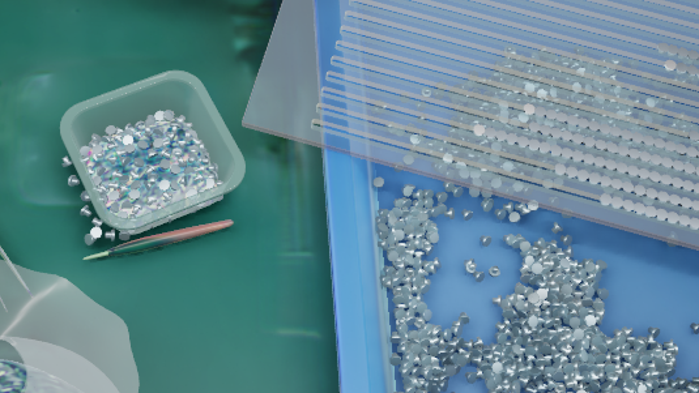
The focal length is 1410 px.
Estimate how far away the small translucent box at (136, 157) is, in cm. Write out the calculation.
Real span ≈ 8.2 cm
Edges: (82, 183), (222, 117)
Span in pixels = √((222 - 82)² + (183 - 117)²) = 155 px
Depth = focal length × real span / span in pixels = 1410 × 8.2 / 155 = 74.6 cm
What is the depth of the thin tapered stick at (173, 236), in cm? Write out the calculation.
Real span ≈ 8.1 cm
Edges: (83, 259), (233, 221)
Span in pixels = √((233 - 83)² + (259 - 221)²) = 155 px
Depth = focal length × real span / span in pixels = 1410 × 8.1 / 155 = 73.7 cm
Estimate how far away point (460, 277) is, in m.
0.743
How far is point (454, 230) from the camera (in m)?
0.758
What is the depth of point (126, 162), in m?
0.755
